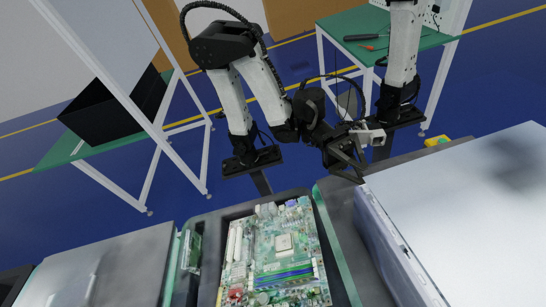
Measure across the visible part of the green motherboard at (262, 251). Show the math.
True size ≈ 23.5 cm
Endpoints: (225, 251), (321, 251)
Size in pixels = 321 - 225 = 96 px
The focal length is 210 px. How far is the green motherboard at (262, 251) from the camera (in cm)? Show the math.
Depth = focal length * true size / size in pixels = 210 * 23.5 / 96 = 51.4 cm
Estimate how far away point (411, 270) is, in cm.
30.0
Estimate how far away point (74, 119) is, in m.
1.209
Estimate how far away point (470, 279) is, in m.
0.276
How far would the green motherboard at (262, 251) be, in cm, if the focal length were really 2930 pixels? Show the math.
Depth = focal length * true size / size in pixels = 2930 * 23.5 / 96 = 717.2 cm
